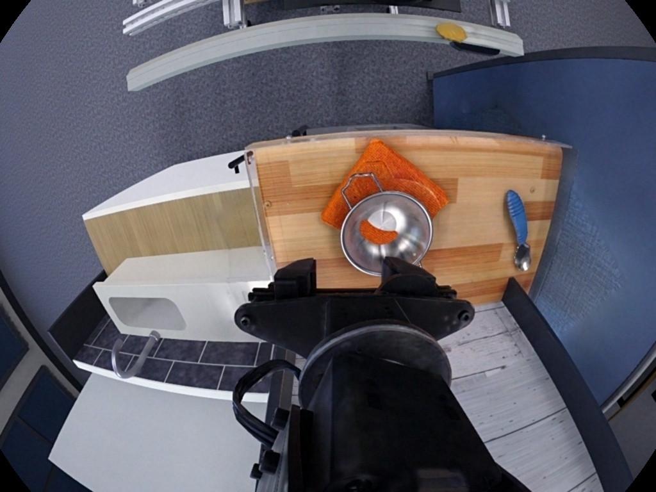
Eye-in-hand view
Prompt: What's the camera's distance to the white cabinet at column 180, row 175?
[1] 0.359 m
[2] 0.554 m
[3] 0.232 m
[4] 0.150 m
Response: [2] 0.554 m

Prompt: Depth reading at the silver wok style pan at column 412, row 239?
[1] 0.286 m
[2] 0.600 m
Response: [1] 0.286 m

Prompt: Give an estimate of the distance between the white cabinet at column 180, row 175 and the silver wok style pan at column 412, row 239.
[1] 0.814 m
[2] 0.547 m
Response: [2] 0.547 m

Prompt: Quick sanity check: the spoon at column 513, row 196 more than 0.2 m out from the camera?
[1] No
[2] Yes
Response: [2] Yes

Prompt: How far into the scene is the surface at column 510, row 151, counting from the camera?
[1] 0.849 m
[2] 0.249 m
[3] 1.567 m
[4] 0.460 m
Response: [2] 0.249 m

